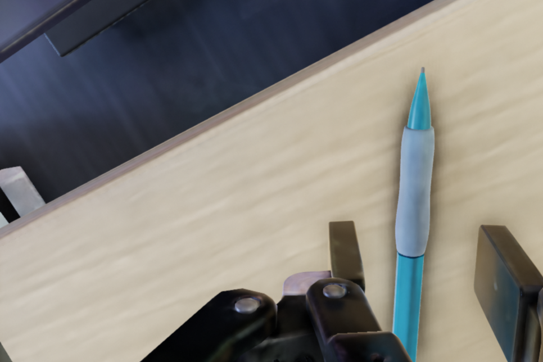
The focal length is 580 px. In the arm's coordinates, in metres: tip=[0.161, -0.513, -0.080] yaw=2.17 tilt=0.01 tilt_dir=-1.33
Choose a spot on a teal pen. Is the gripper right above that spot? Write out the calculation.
Teal pen: at (415, 218)
Going straight down, the gripper lands at: (409, 236)
Offset right in the image ~ 0.002 m
Offset up in the image ~ 0.006 m
Image right, in the arm's axes = (cos(yaw), sin(yaw)) = (cos(2.17), sin(2.17)) = (-0.564, 0.826)
Image up, in the arm's axes = (-sin(yaw), cos(yaw)) = (-0.826, -0.564)
Move = offset right * image right + offset up * image up = 0.002 * (-0.564, 0.826) + 0.006 * (-0.826, -0.564) = (-0.006, -0.002) m
New position = tip + move = (0.161, -0.513) + (-0.006, -0.002) = (0.155, -0.515) m
Distance to move = sqrt((-0.006)**2 + (-0.002)**2) = 0.006 m
Lined up (within 0.02 m)? 0.006 < 0.02, so yes
